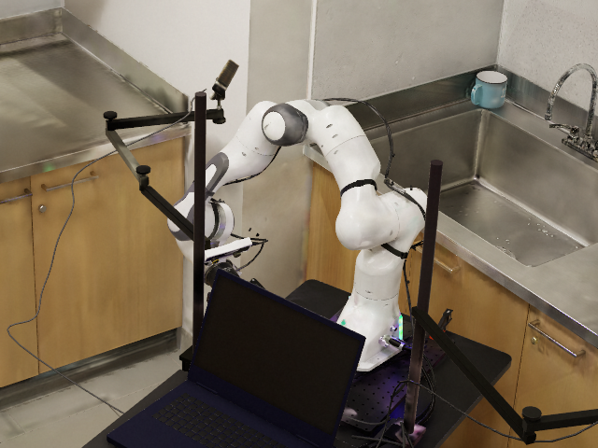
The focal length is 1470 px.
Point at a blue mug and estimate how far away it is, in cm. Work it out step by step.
Pixel: (488, 81)
Endpoints: (474, 86), (505, 91)
Apparent size = √((505 - 474)² + (91 - 86)²) = 31 px
Real size ≈ 10.4 cm
Distance from the camera = focal length · real size / apparent size = 1470 · 10.4 / 31 = 493.2 cm
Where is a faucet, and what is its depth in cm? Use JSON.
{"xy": [579, 144], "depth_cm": 438.9}
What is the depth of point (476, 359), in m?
3.624
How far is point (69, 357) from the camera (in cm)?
458.6
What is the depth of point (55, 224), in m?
4.326
